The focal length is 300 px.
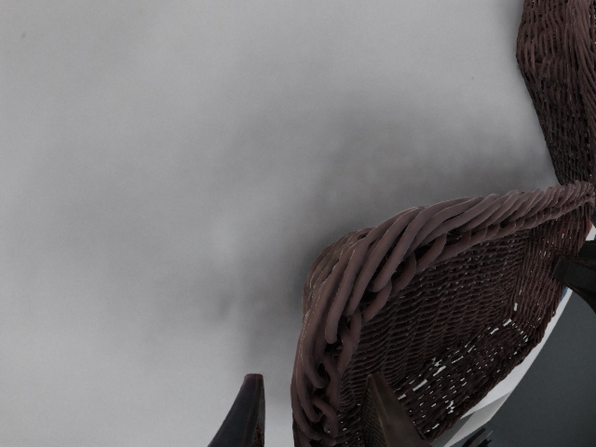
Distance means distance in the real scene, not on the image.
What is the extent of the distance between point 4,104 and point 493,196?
17.6cm

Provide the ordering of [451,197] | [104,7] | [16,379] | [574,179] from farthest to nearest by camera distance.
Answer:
[574,179] → [451,197] → [16,379] → [104,7]

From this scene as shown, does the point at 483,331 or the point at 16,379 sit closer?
the point at 16,379

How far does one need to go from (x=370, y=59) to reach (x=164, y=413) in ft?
0.700

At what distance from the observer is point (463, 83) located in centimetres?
14.7

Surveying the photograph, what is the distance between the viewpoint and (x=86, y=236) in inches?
3.65

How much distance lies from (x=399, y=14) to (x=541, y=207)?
11.3 centimetres

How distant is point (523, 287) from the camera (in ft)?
0.782

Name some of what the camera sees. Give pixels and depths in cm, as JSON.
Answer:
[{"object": "dark brown basket", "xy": [329, 333], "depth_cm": 6.6}]

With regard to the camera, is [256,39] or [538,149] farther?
[538,149]

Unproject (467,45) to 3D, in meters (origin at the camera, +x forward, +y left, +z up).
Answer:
(0.140, -0.105, 0.110)

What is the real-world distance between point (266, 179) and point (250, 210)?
0.014 meters

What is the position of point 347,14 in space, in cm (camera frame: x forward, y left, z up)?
(10.6, -2.2, 9.1)

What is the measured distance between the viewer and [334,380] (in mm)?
73

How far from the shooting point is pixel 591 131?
133 mm

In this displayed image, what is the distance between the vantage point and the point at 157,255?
108mm

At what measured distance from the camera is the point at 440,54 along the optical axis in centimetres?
13.3

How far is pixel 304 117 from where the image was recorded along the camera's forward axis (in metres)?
0.115
